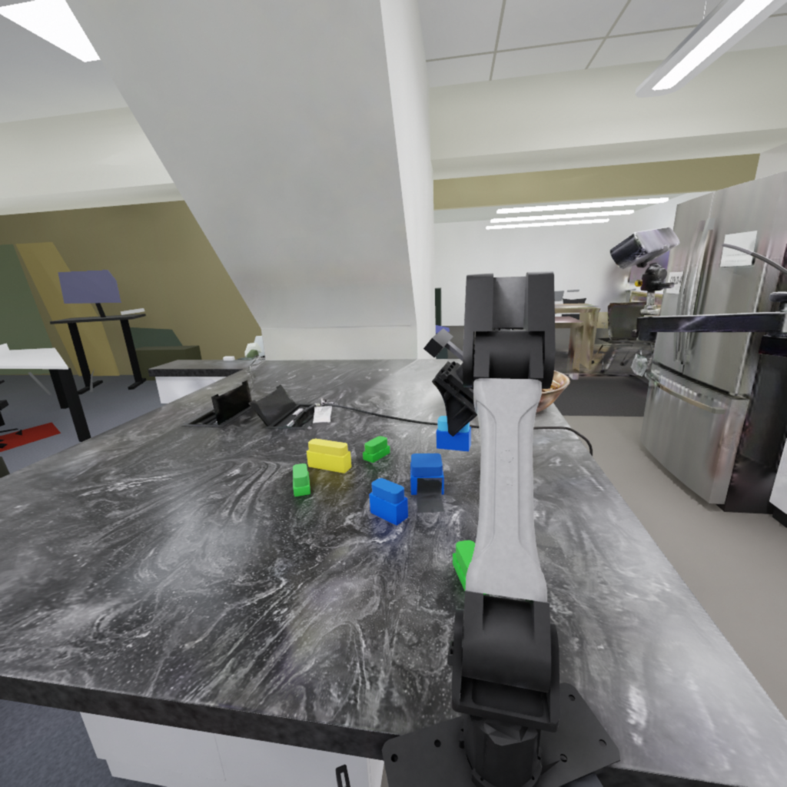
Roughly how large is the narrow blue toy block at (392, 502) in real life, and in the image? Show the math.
True size ≈ 7.2 cm
Opposite edges: (369, 493), (407, 509)
Size in the image = √((407 - 369)² + (509 - 493)²) = 41 px
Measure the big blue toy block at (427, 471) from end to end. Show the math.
True size ≈ 8.0 cm
Opposite edges: (427, 453), (427, 494)
Size in the image = 494 - 453 = 41 px
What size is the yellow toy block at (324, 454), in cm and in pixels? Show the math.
True size ≈ 10.1 cm
Opposite edges: (306, 452), (351, 459)
Size in the image = √((351 - 306)² + (459 - 452)²) = 46 px
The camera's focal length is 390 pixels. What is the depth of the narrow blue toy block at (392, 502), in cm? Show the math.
Distance = focal length · true size / size in the image = 390 · 7.2 / 41 = 68.5 cm
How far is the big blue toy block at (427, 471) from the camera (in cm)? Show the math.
Distance = focal length · true size / size in the image = 390 · 8.0 / 41 = 76.1 cm
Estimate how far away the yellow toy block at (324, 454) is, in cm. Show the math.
Distance = focal length · true size / size in the image = 390 · 10.1 / 46 = 85.6 cm
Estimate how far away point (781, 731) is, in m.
0.347
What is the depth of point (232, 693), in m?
0.398
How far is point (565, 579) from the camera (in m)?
0.528
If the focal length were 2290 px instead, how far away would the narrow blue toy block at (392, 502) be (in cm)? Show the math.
Distance = focal length · true size / size in the image = 2290 · 7.2 / 41 = 402.1 cm
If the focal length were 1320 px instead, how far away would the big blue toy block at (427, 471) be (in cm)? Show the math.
Distance = focal length · true size / size in the image = 1320 · 8.0 / 41 = 257.6 cm
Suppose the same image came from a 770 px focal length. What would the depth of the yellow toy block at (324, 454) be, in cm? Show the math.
Distance = focal length · true size / size in the image = 770 · 10.1 / 46 = 169.1 cm
